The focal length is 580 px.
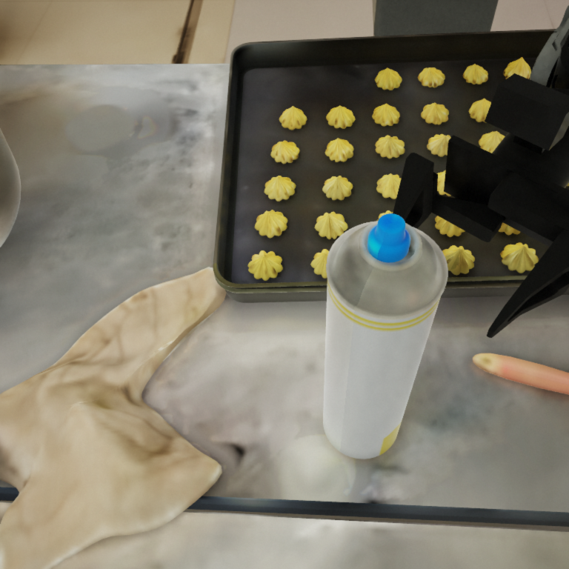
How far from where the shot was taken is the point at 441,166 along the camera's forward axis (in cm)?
67.2

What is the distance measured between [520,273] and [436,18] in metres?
0.523

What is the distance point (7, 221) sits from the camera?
0.554 m

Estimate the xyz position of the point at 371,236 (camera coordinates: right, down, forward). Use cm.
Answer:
(4.5, -2.5, 30.4)

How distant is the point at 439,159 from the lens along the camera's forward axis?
2.225 ft

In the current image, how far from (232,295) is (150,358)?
0.329 feet

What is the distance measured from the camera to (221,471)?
0.485 metres

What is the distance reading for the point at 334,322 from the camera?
34.2 cm

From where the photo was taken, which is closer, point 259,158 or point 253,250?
point 253,250

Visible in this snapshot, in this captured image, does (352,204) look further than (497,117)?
Yes

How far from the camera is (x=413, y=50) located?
78.3cm

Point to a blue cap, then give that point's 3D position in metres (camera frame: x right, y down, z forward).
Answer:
(384, 246), at (0.051, -0.019, 0.298)

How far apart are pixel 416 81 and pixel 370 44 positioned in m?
0.080

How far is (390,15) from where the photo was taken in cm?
91.3

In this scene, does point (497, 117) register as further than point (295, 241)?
No

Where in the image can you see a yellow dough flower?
[282,155]

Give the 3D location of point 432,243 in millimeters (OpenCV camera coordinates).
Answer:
(84, -23, 331)

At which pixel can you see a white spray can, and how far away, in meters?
(399, 299), 0.303 meters

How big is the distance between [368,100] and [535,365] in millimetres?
398

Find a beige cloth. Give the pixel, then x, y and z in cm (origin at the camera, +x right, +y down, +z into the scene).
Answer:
(76,487), at (-15.9, 15.5, 44.6)

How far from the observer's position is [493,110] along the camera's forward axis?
35.0cm

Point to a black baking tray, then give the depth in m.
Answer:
(246,293), 0.564 m
